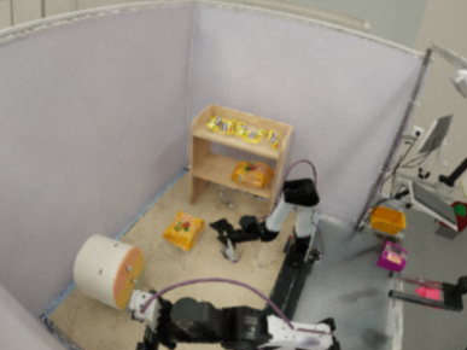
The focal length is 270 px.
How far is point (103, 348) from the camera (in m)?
0.64
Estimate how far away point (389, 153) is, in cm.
115.3
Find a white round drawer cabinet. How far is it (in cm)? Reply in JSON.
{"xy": [117, 272], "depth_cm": 69.9}
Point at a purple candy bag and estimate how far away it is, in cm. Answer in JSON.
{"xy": [393, 252], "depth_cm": 117.1}
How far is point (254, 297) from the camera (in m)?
0.97
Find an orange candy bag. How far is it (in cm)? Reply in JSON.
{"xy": [184, 235], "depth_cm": 109.6}
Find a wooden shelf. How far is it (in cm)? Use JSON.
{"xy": [202, 167], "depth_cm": 128.3}
